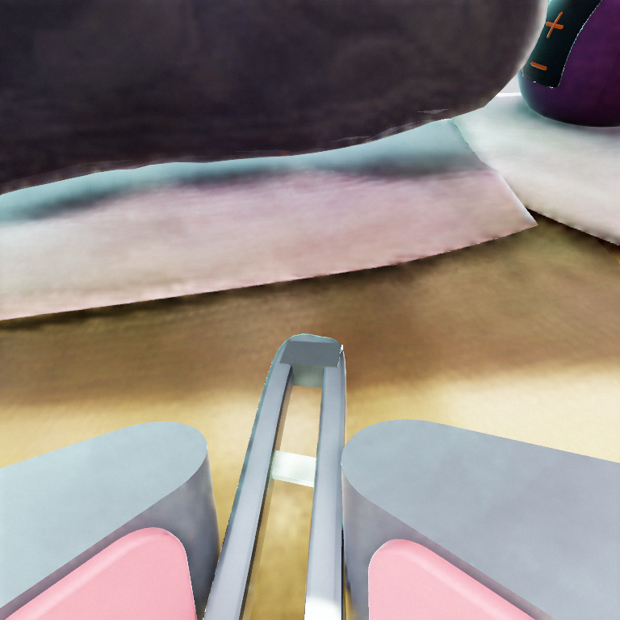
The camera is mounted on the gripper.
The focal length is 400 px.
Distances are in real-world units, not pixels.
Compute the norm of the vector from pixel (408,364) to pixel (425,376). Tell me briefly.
Somewhere around 0.9 cm.
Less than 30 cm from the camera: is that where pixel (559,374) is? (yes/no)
Yes.
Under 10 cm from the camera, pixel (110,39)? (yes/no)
No.
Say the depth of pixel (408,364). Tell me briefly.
It's roughly 17.4 cm from the lens.
